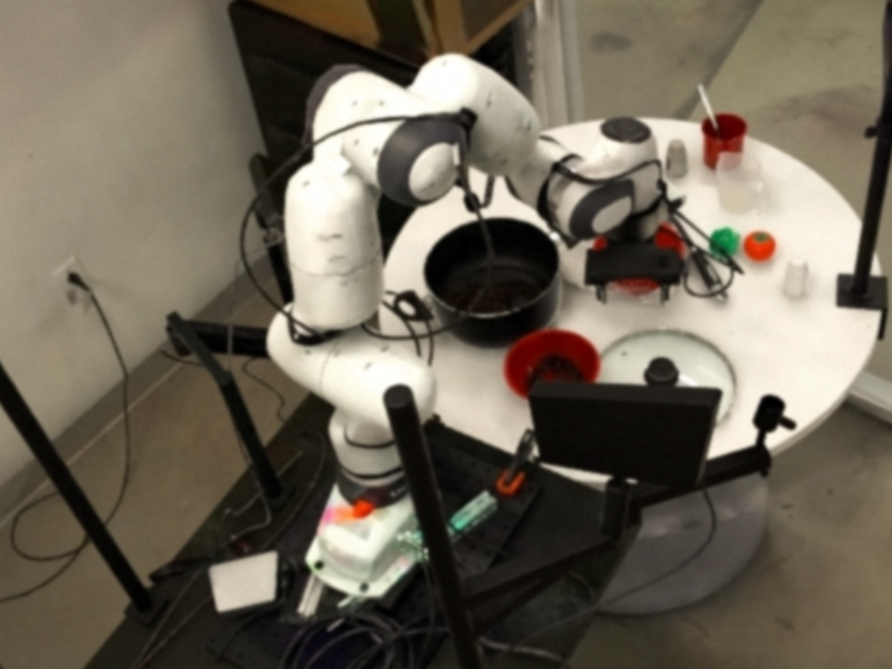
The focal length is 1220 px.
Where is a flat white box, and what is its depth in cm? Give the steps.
Location: (256, 587)
Endpoints: (214, 592), (278, 578)
Apparent span = sqrt((278 - 214)^2 + (592 - 578)^2) = 66 px
True span: about 9.7 cm
Distance = focal length * true span / apparent span = 1220 * 9.7 / 66 = 179.3 cm
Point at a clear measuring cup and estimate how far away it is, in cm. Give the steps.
Location: (734, 179)
Endpoints: (743, 153), (743, 211)
Apparent span = 211 - 153 = 58 px
True span: about 10.8 cm
Distance = focal length * true span / apparent span = 1220 * 10.8 / 58 = 227.2 cm
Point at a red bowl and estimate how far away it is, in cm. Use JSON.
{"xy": [528, 346], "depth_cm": 210.7}
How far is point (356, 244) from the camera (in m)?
1.383
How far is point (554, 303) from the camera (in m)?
2.147
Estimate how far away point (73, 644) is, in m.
2.735
